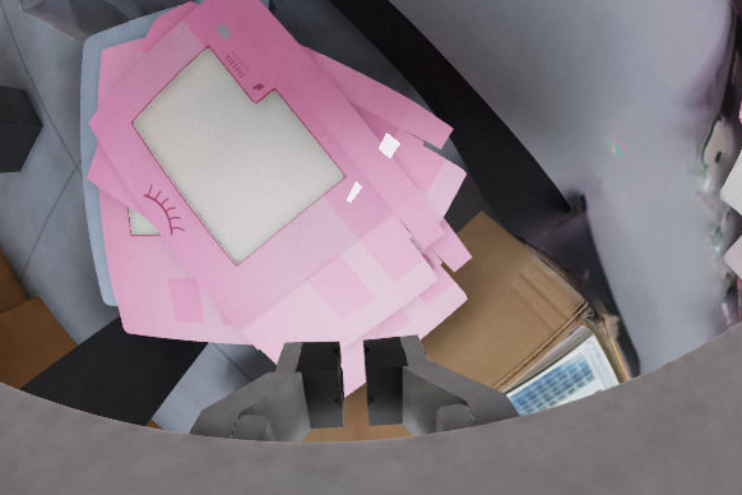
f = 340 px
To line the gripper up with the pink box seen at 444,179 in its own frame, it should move 7.4 cm to the right and 4.5 cm up.
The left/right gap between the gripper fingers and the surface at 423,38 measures 4.7 cm to the right.
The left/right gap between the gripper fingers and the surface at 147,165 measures 16.9 cm to the left.
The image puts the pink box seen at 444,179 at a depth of 26.0 cm.
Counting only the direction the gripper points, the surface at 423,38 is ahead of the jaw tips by 12.6 cm.
